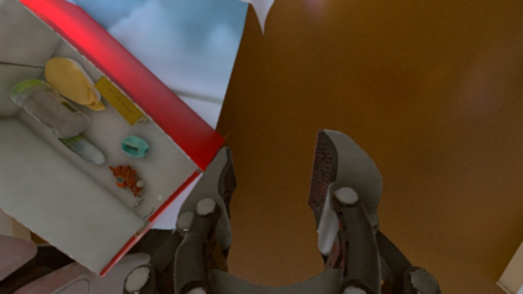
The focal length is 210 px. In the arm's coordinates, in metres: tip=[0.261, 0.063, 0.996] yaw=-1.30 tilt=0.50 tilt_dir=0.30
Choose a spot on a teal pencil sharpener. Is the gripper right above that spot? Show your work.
Teal pencil sharpener: pixel (131, 149)
Spot straight below the gripper: (274, 99)
Offset right in the image ≈ -0.211 m
Offset up in the image ≈ -0.035 m
Image right, in the arm's axes = (cos(yaw), sin(yaw)) = (cos(-1.30), sin(-1.30)) = (0.267, -0.964)
Image up, in the arm's axes = (-sin(yaw), cos(yaw)) = (0.964, 0.267)
Move = offset right · image right + offset up · image up = -0.211 · (0.267, -0.964) + (-0.035) · (0.964, 0.267) = (-0.090, 0.194) m
Goal = tip + move = (0.261, 0.063) + (-0.090, 0.194) = (0.171, 0.257) m
Distance to move = √((-0.090)² + 0.194²) = 0.214 m
Lined up (within 0.02 m)? 0.214 ≥ 0.02, so no
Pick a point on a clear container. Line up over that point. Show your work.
Clear container: pixel (61, 124)
Spot straight below the gripper: (274, 99)
Offset right in the image ≈ -0.279 m
Offset up in the image ≈ 0.009 m (as if seen from straight overhead; perspective puts the point's pixel below the landing spot)
Image right, in the arm's axes = (cos(yaw), sin(yaw)) = (cos(-1.30), sin(-1.30)) = (0.267, -0.964)
Image up, in the arm's axes = (-sin(yaw), cos(yaw)) = (0.964, 0.267)
Move = offset right · image right + offset up · image up = -0.279 · (0.267, -0.964) + 0.009 · (0.964, 0.267) = (-0.066, 0.271) m
Goal = tip + move = (0.261, 0.063) + (-0.066, 0.271) = (0.195, 0.334) m
Distance to move = √((-0.066)² + 0.271²) = 0.279 m
Lined up before the move (within 0.02 m)? 0.279 ≥ 0.02, so no
